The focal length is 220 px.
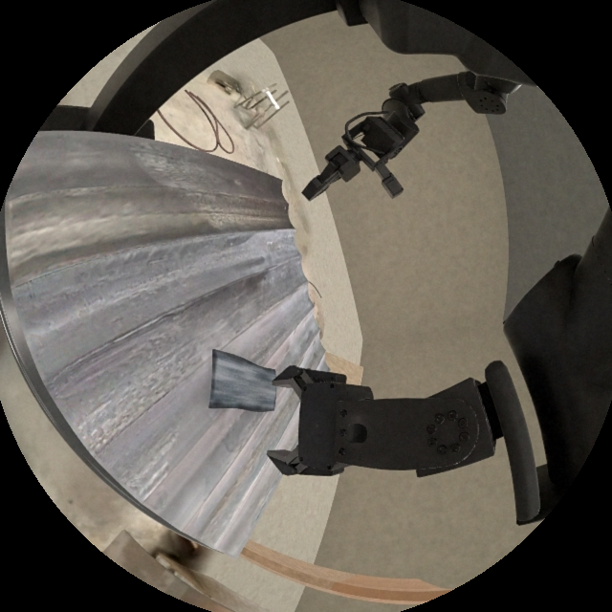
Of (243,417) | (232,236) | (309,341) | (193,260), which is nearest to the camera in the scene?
(193,260)

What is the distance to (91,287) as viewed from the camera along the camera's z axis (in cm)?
10.7

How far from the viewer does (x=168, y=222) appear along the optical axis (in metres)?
0.182

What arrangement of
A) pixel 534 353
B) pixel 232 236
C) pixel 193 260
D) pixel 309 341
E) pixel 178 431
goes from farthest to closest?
pixel 309 341 → pixel 232 236 → pixel 193 260 → pixel 178 431 → pixel 534 353

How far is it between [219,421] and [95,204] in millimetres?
242

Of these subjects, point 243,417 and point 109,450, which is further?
point 243,417

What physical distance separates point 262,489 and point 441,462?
0.288m

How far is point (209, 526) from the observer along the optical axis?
0.141 m

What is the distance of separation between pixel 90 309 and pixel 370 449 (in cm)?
21.2

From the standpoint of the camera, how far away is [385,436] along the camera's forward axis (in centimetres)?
10.3

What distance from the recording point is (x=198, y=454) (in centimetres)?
17.0

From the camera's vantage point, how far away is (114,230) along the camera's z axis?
0.412ft

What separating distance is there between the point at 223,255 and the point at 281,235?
0.180 meters

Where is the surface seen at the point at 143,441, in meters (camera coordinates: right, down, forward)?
(-0.135, 0.113, 0.124)

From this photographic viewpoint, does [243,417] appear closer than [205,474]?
No

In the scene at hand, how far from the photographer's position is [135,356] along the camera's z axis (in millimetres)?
138

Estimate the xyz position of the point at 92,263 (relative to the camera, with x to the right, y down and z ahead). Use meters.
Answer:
(-0.155, -0.031, 0.104)

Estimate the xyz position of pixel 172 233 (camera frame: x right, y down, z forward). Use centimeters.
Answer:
(-13.2, -7.2, 18.3)

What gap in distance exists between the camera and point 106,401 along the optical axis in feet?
0.345

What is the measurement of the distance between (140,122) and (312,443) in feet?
2.574

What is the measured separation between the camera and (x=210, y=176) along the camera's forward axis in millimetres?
241

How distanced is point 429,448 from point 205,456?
0.213m
